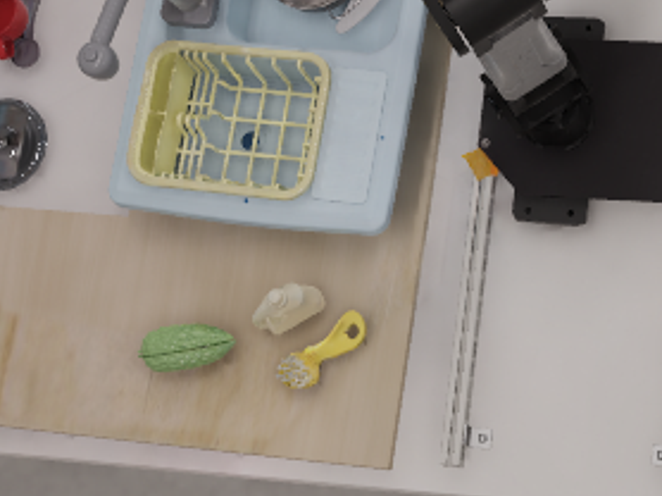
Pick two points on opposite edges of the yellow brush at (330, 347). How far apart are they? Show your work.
Real size ~ 9.3 cm
Edges: (283, 383), (363, 323)
Size in the image = sqrt((363 - 283)**2 + (383 - 323)**2) = 100 px
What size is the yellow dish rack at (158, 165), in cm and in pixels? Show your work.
Real size ~ 18.6 cm
Edges: (135, 109), (323, 129)
Size in the image = sqrt((323 - 135)**2 + (129 - 109)**2) = 189 px
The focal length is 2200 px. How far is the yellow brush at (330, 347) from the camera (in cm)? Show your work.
Depth = focal length * real size / size in the image = 2200 * 9.3 / 100 = 204.6 cm
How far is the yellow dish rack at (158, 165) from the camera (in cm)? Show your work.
Depth = focal length * real size / size in the image = 2200 * 18.6 / 189 = 216.5 cm
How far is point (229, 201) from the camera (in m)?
2.036
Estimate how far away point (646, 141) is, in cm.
202.2
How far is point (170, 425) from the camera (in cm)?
208.7
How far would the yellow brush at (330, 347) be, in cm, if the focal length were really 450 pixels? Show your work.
Depth = focal length * real size / size in the image = 450 * 9.3 / 100 = 41.9 cm
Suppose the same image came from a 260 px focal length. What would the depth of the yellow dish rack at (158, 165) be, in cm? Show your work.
Depth = focal length * real size / size in the image = 260 * 18.6 / 189 = 25.6 cm
